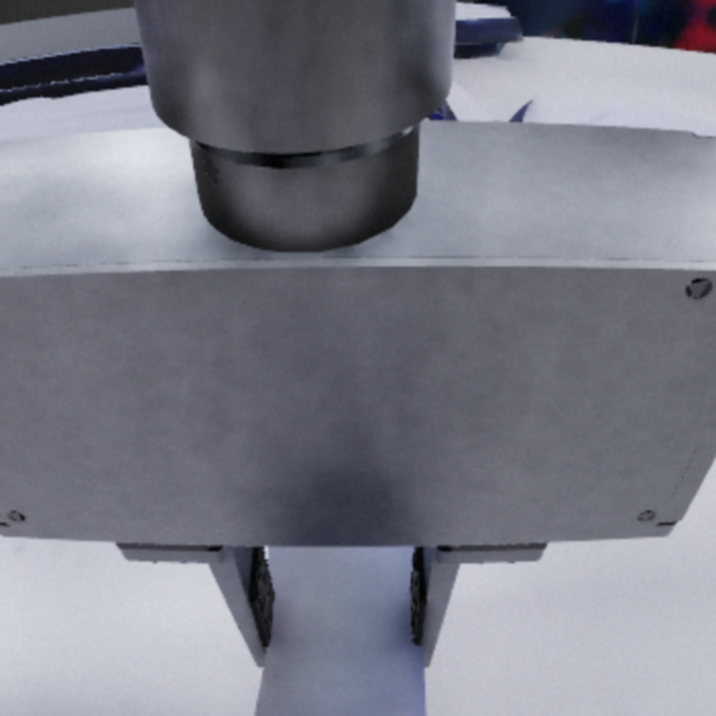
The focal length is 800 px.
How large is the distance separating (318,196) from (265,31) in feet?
0.095

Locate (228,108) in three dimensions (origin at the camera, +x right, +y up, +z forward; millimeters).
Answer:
(-17, 32, 99)

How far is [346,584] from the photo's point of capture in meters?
0.270

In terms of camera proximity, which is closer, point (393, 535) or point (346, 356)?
point (346, 356)

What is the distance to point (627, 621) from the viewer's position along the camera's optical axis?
1.173ft

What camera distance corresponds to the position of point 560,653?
1.130 ft

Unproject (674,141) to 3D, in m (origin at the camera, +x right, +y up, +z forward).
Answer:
(0.062, 0.042, 0.144)

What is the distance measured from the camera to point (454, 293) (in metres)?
0.122

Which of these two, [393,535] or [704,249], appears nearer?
[704,249]

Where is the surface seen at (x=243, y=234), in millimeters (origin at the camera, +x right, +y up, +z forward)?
(-18, 19, 121)

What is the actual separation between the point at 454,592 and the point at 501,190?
0.285 metres

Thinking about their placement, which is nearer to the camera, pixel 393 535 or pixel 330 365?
pixel 330 365

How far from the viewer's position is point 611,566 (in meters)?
0.387

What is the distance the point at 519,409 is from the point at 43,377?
3.40 inches

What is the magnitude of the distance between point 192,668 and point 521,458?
0.815ft

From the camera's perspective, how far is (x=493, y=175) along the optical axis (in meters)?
0.135

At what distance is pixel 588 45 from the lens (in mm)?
1385

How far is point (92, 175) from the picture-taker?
138mm

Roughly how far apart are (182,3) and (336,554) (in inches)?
8.81

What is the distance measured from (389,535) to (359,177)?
9.0cm

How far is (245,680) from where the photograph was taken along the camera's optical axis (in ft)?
1.104
